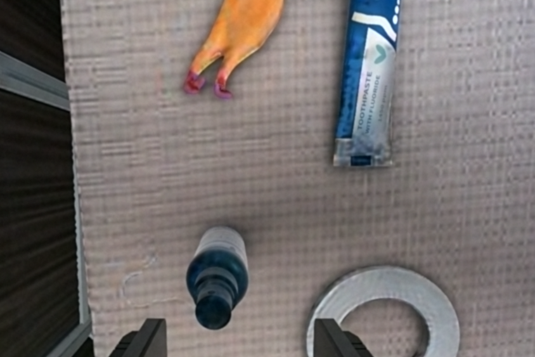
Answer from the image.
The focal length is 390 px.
Give the along-axis distance from the fingertip plane to the point at 511,52. Answer in millimetres. Digits only. -> 190
Left or right: where is the point at 511,52 relative to the jaws? -> right
Check the wrist cam and decide if the hand goes up or down to aim at the point at 511,52. -> up
